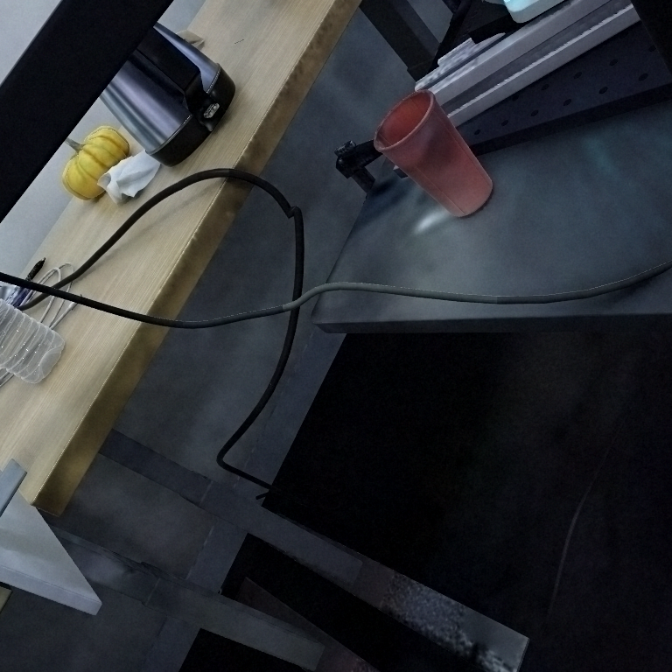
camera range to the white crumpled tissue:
0.859 meters
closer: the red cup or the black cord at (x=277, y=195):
the red cup
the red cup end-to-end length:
0.097 meters
